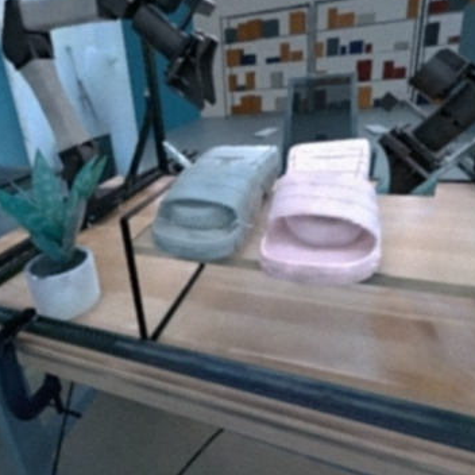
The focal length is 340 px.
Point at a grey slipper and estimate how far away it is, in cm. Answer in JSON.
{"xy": [211, 185], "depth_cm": 37.2}
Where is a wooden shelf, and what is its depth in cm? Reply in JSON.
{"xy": [456, 261], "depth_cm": 29.4}
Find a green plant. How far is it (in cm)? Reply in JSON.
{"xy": [62, 271], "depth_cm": 49.2}
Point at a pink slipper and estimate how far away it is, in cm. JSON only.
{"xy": [286, 262], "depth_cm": 26.4}
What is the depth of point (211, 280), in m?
0.560
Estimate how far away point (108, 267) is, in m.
0.628
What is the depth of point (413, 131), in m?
0.586
